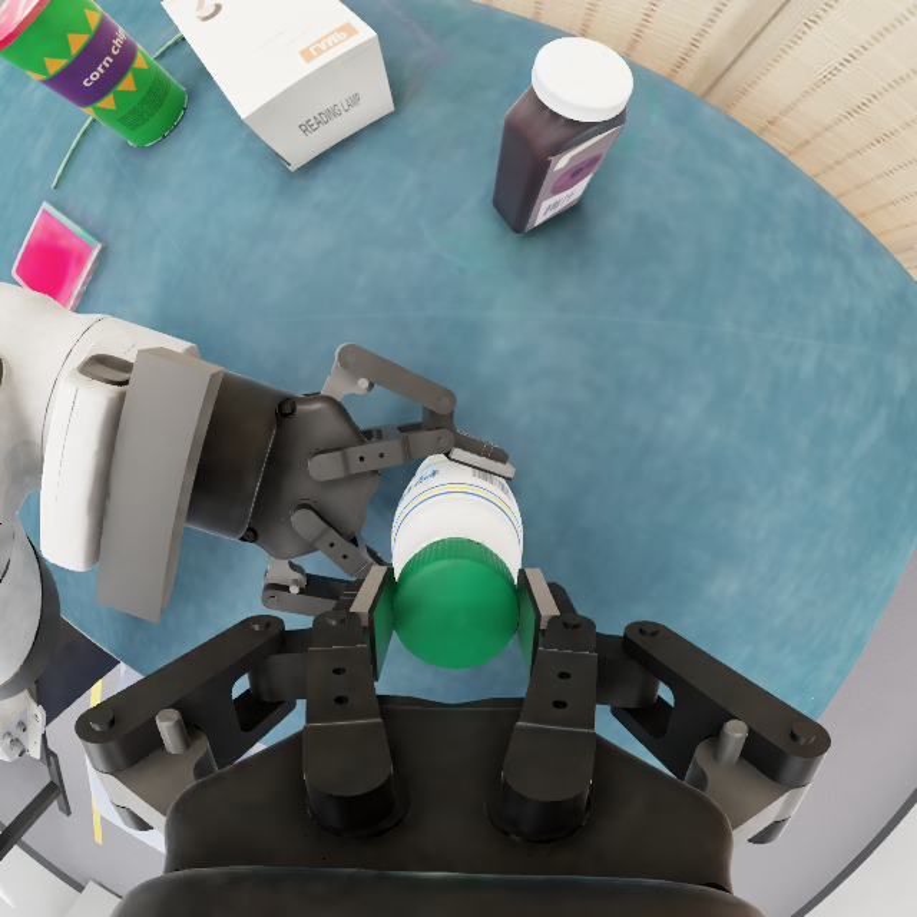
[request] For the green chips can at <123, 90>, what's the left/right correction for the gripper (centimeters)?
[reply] left 26.2 cm
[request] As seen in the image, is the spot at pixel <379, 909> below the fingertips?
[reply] yes
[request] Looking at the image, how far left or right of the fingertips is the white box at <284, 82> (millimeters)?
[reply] left 109 mm
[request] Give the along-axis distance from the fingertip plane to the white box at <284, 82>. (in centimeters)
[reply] approximately 10.5 cm
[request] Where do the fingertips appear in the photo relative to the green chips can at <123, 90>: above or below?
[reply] below
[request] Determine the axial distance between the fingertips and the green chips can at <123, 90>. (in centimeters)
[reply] approximately 11.5 cm
